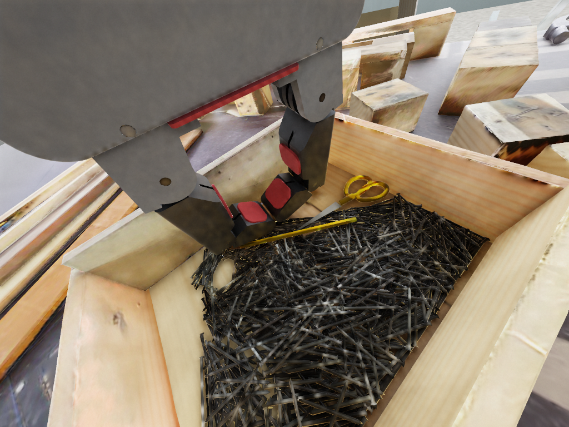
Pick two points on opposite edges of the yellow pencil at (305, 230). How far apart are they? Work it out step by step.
Actual span ≈ 16.3 cm
Endpoints: (228, 249), (356, 219)
Span in the image = √((356 - 228)² + (249 - 219)²) = 131 px
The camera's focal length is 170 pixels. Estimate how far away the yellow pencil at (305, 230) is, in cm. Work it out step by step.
Distance from the camera = focal length · actual span / span in the image = 170 · 16.3 / 131 = 21.2 cm
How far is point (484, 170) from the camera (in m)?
0.145
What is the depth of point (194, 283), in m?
0.209
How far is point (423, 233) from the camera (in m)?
0.189
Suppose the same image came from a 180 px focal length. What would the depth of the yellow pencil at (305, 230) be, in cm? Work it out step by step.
Distance from the camera = focal length · actual span / span in the image = 180 · 16.3 / 131 = 22.4 cm
